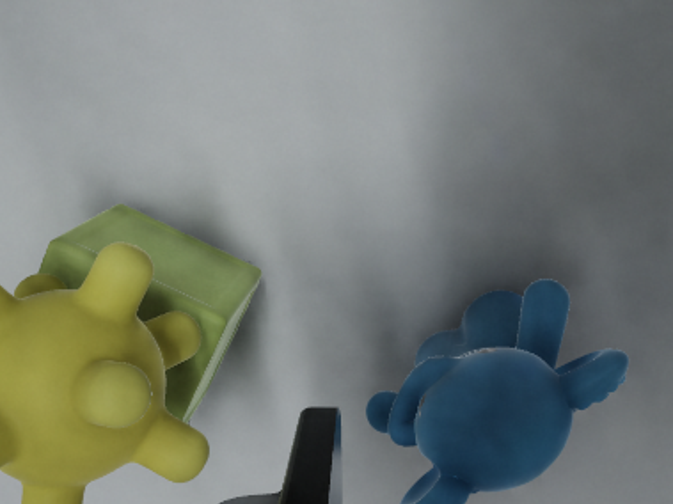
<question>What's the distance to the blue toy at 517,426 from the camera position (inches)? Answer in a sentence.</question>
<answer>I'd estimate 7.9 inches.</answer>
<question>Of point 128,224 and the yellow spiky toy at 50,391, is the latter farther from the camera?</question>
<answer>no</answer>
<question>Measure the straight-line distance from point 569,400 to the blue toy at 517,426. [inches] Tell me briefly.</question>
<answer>Roughly 0.7 inches in a straight line.</answer>
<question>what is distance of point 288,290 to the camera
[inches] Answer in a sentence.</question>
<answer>I'd say 11.3 inches.</answer>
